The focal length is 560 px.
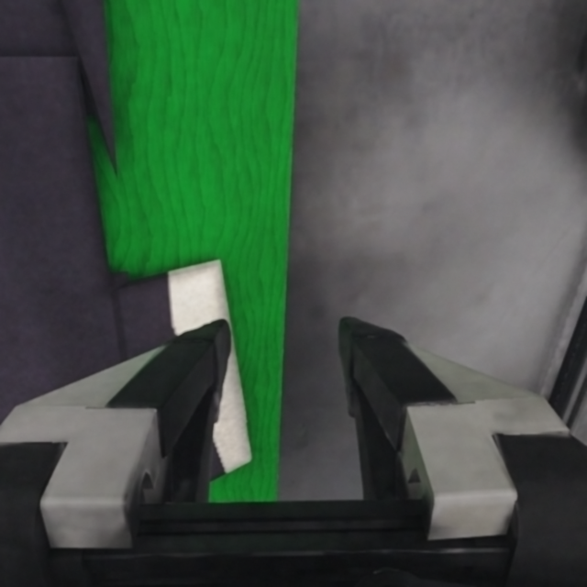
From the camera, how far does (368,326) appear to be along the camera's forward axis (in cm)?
15.2

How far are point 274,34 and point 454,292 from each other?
229mm

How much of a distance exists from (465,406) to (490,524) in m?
0.019

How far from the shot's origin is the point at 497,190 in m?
0.331

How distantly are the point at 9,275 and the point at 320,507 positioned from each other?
0.496 feet

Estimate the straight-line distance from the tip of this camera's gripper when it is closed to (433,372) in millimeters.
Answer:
65

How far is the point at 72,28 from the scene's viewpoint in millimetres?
158

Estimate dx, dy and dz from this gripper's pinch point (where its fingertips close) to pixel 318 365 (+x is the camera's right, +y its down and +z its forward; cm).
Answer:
(1.9, 3.6, 19.4)

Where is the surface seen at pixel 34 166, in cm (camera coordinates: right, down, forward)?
(-8.0, -3.9, 17.5)

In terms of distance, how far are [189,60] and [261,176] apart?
4.7 cm

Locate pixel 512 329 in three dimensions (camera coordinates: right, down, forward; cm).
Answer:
(15.5, 2.6, 40.1)

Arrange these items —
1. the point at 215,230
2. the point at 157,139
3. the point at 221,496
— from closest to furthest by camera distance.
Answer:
the point at 157,139 < the point at 215,230 < the point at 221,496

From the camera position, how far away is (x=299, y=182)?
29.2 centimetres

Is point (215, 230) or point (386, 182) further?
point (386, 182)

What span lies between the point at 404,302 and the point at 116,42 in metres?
0.238

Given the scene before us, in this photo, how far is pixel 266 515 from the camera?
3.46 inches

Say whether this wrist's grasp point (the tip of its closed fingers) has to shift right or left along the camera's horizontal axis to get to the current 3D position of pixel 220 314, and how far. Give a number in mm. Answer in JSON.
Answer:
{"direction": "left", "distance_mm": 27}

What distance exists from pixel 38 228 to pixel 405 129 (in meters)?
0.189

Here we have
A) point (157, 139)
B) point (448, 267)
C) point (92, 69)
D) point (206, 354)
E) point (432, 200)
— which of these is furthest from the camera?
point (448, 267)

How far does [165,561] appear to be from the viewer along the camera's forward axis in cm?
8.2

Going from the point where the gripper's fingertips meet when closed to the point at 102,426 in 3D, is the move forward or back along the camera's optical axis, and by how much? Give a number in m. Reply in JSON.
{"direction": "back", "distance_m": 0.080}

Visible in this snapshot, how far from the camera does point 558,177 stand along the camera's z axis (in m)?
0.340

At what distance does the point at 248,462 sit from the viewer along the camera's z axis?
287 mm

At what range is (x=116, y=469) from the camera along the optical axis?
8.2 cm

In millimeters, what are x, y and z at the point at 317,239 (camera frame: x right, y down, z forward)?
(14, -30, 313)

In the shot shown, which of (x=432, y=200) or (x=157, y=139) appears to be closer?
(x=157, y=139)

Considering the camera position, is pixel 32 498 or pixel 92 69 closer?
pixel 32 498
